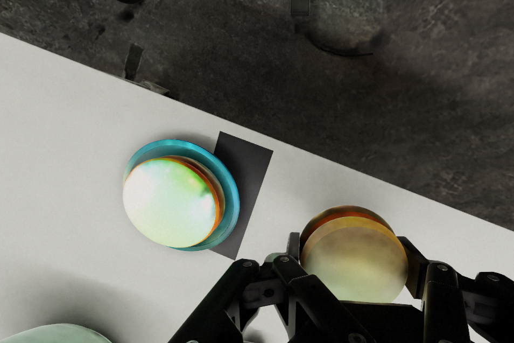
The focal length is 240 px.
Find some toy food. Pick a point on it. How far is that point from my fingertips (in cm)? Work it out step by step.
Where the fingertips would meet: pixel (345, 244), depth ≈ 16.9 cm
Toy food: pixel (163, 196), depth ≈ 17.5 cm
Ahead = object depth − fingertip depth = 17.5 − 16.9 = 0.6 cm
Right of the fingertips ≈ -13.3 cm
Down from the fingertips ≈ -3.4 cm
Distance = √(ahead² + right² + down²) = √(0.6² + (-13.3)² + (-3.4)²) = 13.7 cm
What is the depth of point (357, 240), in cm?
12.8
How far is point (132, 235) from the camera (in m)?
0.223
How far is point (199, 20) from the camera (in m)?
0.873
